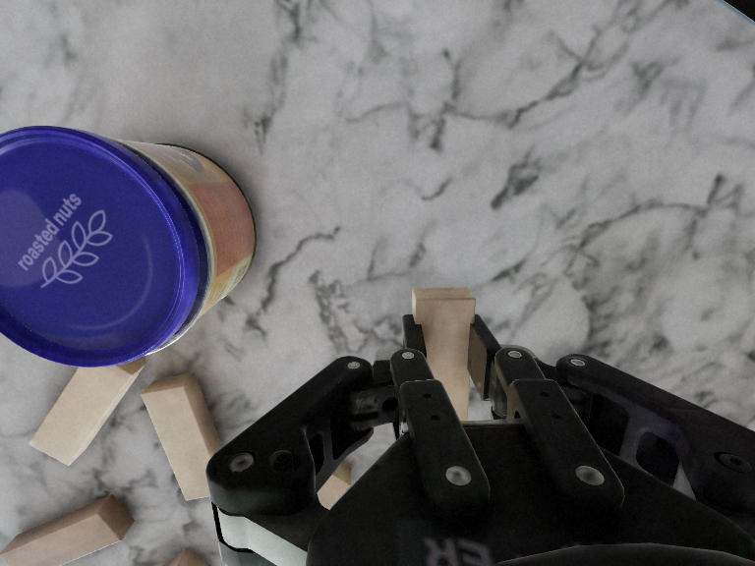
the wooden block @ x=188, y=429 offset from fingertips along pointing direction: 21mm.
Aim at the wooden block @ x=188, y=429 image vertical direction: Down.
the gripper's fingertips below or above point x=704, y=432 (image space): Above.
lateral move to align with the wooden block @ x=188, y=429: Left by 135mm.
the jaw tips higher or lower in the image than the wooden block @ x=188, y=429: Higher.
